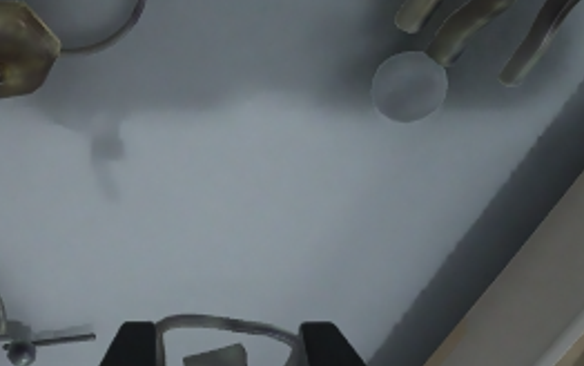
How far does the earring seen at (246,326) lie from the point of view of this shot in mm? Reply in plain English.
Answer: The camera is 128 mm from the earring seen at (246,326).
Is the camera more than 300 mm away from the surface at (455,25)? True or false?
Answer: False
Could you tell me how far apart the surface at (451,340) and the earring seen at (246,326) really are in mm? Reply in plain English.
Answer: Best guess: 74 mm.
